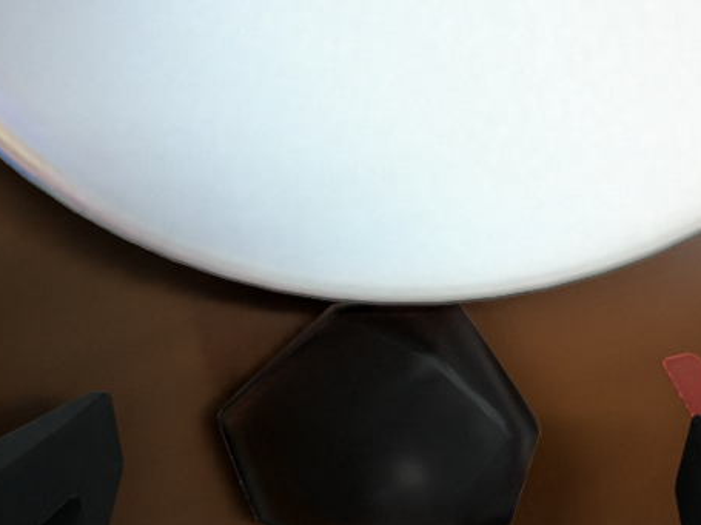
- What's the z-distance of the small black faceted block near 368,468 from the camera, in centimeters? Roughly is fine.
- 13 centimeters.
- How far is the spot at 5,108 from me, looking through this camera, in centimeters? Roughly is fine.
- 11 centimeters.
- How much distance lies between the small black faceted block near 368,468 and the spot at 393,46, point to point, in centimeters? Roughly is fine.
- 6 centimeters.
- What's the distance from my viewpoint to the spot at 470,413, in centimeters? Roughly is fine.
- 13 centimeters.
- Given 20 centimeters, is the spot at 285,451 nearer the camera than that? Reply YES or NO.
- YES.
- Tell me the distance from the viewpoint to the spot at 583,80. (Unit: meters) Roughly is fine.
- 0.11 meters.
